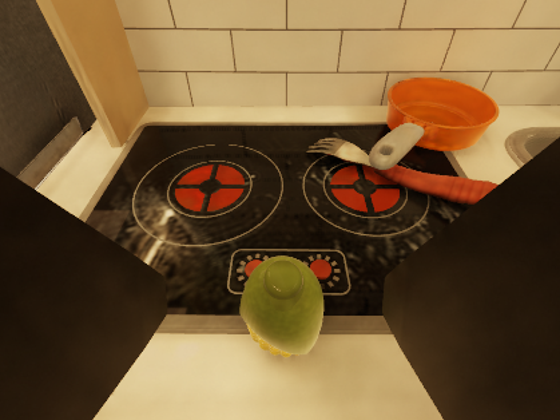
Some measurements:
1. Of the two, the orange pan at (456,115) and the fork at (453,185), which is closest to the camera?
The fork
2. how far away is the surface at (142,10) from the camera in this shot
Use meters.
0.243 m
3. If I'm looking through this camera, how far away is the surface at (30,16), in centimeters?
37.8 cm
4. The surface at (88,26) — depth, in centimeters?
21.0 cm
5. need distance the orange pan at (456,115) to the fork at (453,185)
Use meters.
0.125 m
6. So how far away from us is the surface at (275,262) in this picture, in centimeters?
11.4 cm
